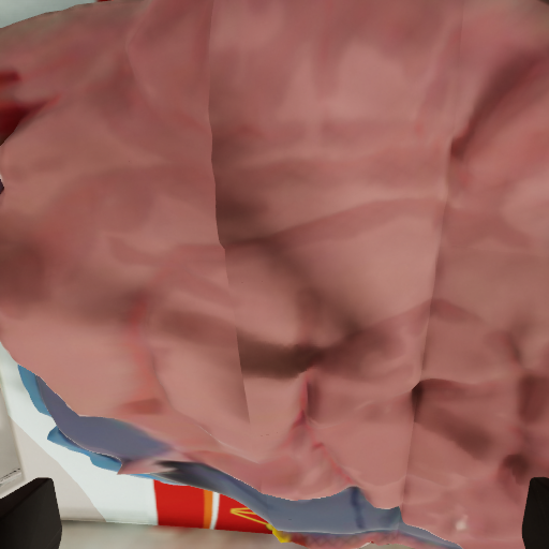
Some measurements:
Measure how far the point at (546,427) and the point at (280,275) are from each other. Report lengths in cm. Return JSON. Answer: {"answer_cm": 6.9}
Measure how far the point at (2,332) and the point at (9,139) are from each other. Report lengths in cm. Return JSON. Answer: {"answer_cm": 4.9}
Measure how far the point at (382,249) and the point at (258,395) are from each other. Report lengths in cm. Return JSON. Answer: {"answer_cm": 4.6}
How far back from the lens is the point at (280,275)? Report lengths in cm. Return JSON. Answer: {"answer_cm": 10.7}
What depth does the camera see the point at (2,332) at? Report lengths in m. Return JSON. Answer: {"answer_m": 0.131}
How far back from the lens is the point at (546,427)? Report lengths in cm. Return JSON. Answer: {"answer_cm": 12.6}
